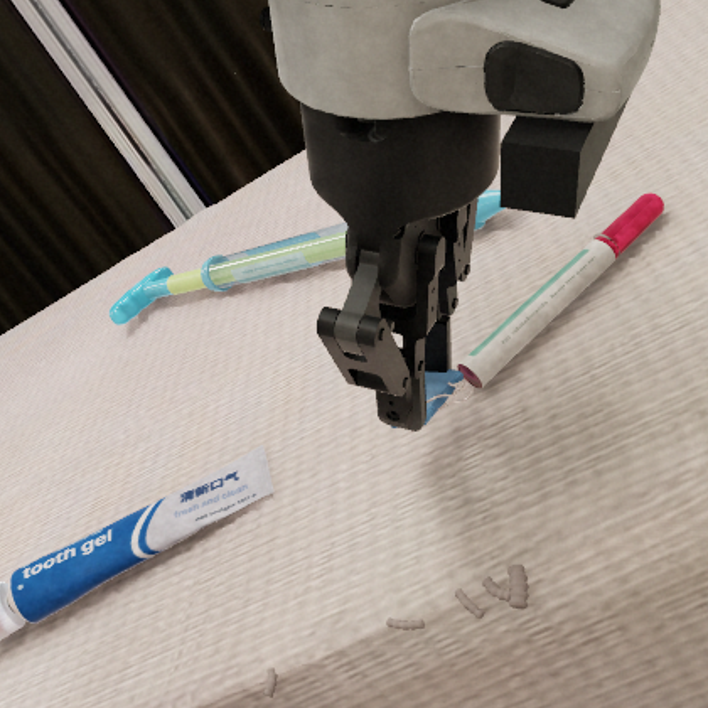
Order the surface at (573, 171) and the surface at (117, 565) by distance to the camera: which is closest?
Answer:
the surface at (573, 171)
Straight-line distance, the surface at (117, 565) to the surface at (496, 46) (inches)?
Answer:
roughly 14.2 inches
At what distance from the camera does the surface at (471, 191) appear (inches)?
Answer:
roughly 14.9 inches
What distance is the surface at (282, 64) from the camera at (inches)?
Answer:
roughly 14.0 inches
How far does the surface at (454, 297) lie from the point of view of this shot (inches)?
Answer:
roughly 18.5 inches
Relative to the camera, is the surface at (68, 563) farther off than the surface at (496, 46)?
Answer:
yes
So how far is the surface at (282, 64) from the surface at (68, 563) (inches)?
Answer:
roughly 12.9 inches
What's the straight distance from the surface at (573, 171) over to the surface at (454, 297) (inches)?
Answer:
roughly 6.0 inches
